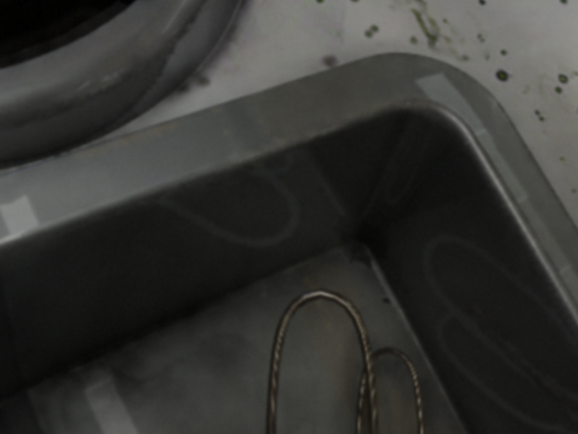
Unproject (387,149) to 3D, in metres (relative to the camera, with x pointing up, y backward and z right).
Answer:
(0.018, -0.115, 0.028)

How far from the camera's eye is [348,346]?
0.144m

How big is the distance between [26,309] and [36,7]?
63mm

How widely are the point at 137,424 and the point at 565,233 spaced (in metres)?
0.138

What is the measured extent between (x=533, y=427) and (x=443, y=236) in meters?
0.061

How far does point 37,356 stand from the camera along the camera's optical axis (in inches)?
4.85

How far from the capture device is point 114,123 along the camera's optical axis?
96 mm

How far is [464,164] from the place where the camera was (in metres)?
0.103

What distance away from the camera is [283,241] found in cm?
13.5

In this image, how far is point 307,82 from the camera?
102mm

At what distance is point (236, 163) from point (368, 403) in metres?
0.060

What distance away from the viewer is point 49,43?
3.85 inches

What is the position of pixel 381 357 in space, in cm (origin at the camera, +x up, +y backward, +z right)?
(-5.3, -14.3, 3.5)

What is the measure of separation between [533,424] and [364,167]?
8.8 cm

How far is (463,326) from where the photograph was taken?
0.394 ft

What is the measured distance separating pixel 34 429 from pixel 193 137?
0.360ft

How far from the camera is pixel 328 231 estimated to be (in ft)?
0.476

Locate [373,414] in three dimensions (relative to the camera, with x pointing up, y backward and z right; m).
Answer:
(-0.043, -0.081, 0.019)
